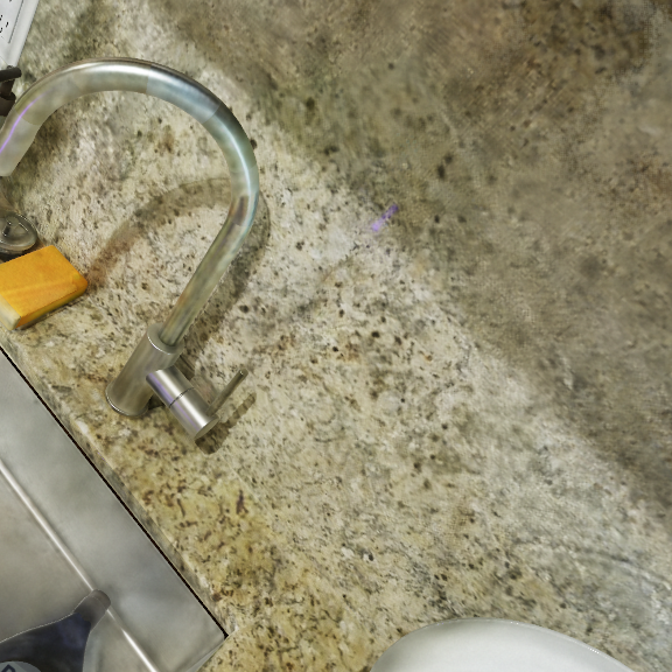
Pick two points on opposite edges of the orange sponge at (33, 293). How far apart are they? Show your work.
Actual span: about 7.1 cm
Edges: (16, 259), (44, 314)
Span in pixels = sqrt((44 - 16)^2 + (314 - 259)^2) = 62 px
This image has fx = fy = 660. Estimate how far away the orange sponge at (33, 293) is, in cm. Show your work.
Depth = focal length * actual span / span in pixels = 660 * 7.1 / 62 = 75.6 cm
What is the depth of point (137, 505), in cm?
64.8
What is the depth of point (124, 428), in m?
0.696
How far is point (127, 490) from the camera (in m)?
0.650
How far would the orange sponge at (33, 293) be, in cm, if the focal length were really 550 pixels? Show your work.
Depth = focal length * actual span / span in pixels = 550 * 7.1 / 62 = 63.0 cm
